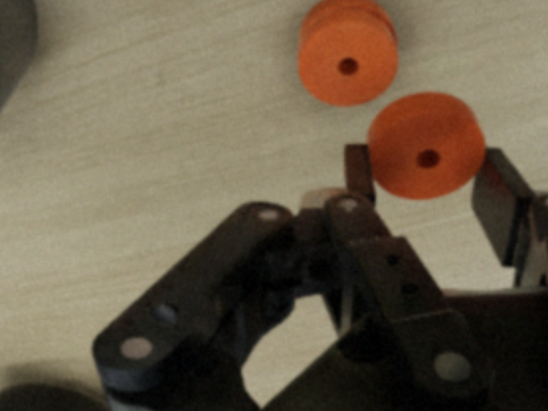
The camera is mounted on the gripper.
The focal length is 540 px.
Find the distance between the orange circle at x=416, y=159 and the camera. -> approximately 16.0 centimeters
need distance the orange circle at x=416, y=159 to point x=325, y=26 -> approximately 5.5 centimeters
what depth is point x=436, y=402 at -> approximately 6.8 centimeters
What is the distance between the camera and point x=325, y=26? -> approximately 17.4 centimeters
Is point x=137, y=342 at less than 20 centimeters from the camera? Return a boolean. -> true
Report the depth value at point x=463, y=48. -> approximately 20.0 centimeters
